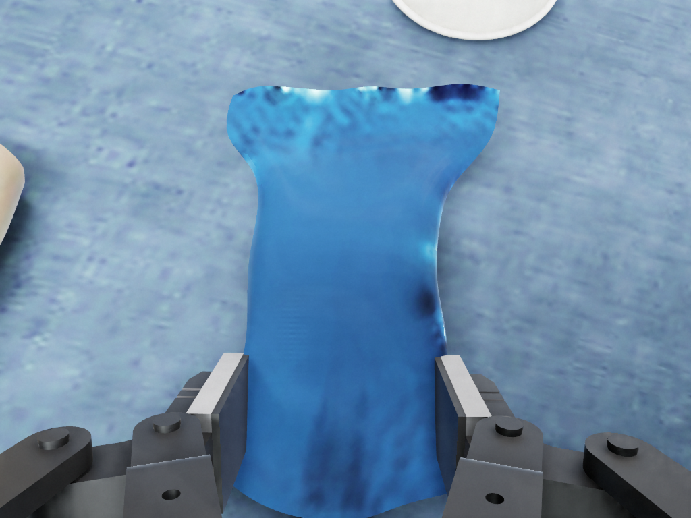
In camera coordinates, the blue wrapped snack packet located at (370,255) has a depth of 14.7 centimetres.
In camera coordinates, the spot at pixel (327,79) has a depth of 21.8 centimetres.
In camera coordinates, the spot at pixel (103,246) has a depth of 19.6 centimetres.
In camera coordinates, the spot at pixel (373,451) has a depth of 14.5 centimetres.
